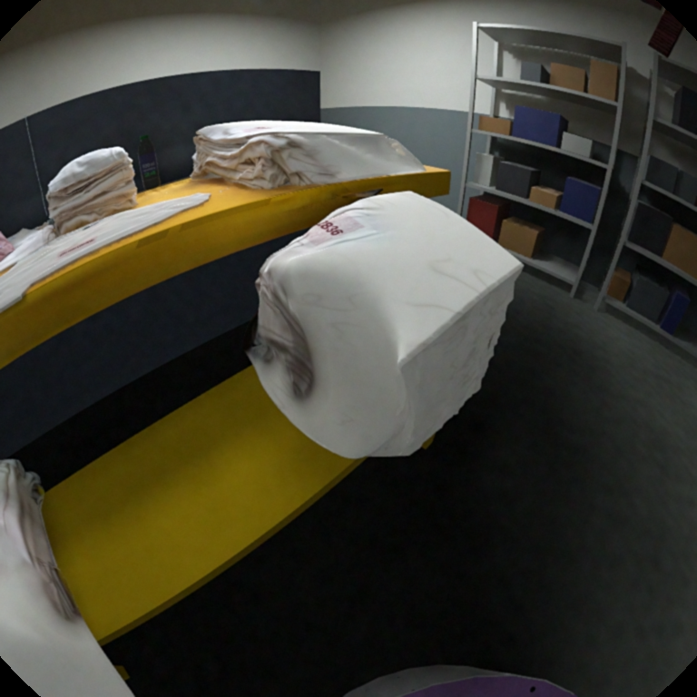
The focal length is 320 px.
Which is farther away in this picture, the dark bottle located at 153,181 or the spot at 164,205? the dark bottle located at 153,181
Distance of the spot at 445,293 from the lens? 373 mm
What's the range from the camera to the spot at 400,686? 330 mm
